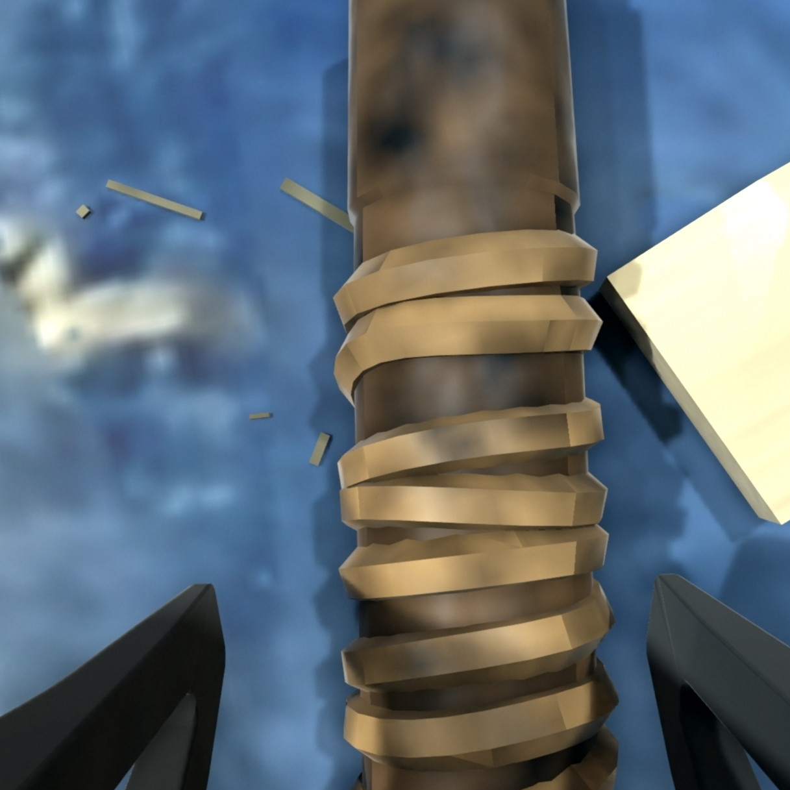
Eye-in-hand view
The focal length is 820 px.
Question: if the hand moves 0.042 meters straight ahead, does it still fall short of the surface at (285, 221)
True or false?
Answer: True.

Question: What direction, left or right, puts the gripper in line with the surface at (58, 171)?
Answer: left

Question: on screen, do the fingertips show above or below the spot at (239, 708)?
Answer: Above.

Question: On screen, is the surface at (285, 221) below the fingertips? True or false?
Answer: False.

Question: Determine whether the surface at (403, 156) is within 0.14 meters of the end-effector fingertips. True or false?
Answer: True.

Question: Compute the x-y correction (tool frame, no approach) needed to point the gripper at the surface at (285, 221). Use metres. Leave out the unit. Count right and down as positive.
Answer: (-0.027, -0.040)

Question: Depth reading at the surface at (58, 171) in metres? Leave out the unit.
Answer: 0.154

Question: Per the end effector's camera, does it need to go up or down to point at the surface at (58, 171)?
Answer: up

